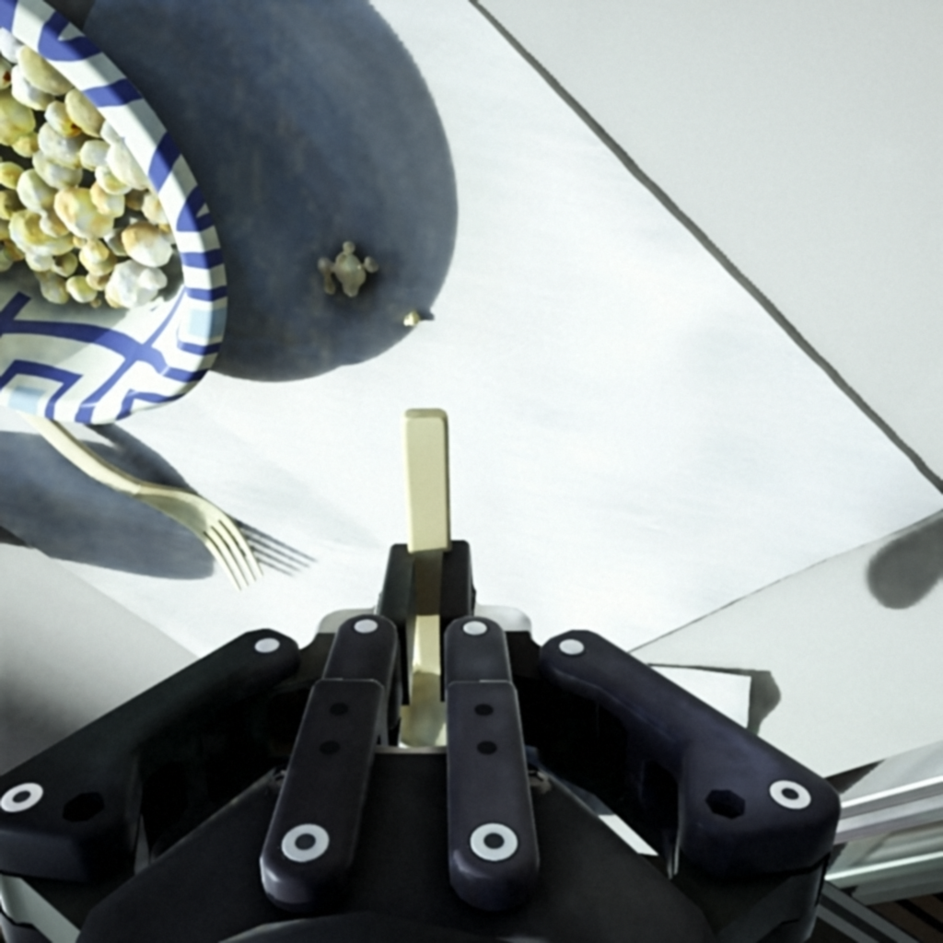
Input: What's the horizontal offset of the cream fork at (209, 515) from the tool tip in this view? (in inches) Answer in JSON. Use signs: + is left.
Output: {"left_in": 4.0}
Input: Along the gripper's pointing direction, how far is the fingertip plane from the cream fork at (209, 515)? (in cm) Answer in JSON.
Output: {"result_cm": 14.7}
